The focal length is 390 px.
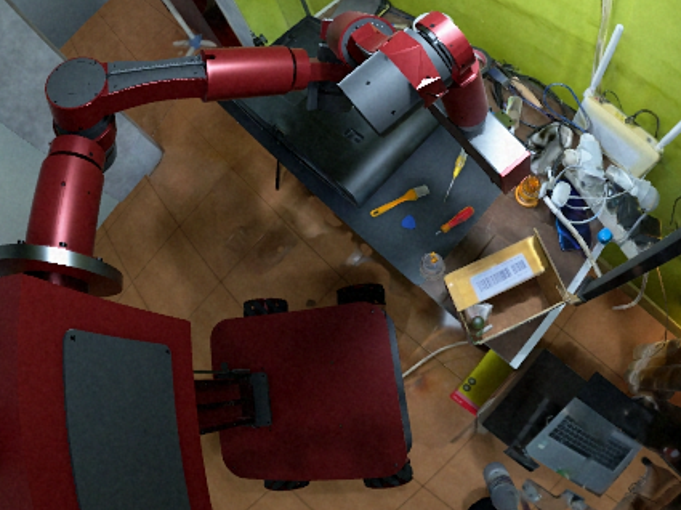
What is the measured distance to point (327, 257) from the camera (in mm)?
1591

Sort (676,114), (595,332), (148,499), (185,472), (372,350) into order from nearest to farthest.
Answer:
(148,499), (185,472), (676,114), (372,350), (595,332)

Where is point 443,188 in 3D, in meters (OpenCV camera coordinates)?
(0.217, -0.140, 0.797)

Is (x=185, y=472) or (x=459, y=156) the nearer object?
(x=185, y=472)

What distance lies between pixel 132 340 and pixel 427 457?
124.3 centimetres

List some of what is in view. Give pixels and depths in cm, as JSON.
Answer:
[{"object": "desk mat", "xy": [422, 172], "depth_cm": 81.8}, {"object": "white router", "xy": [638, 143], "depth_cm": 59.2}, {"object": "brown cardboard box", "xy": [510, 292], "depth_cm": 70.6}]

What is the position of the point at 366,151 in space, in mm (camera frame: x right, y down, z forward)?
(53, -221, 811)

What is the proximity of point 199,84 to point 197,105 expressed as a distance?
5.955 ft

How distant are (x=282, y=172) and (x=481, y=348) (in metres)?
1.141

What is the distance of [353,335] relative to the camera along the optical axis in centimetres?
114.6

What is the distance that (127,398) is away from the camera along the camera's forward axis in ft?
1.180

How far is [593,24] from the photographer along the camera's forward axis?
1.764 ft

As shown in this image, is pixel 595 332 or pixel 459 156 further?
pixel 595 332

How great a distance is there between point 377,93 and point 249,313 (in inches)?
49.33

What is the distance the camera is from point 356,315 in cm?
116.0

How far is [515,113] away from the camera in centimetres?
76.3

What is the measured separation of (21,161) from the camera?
137.0 centimetres

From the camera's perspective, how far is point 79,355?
0.310 m
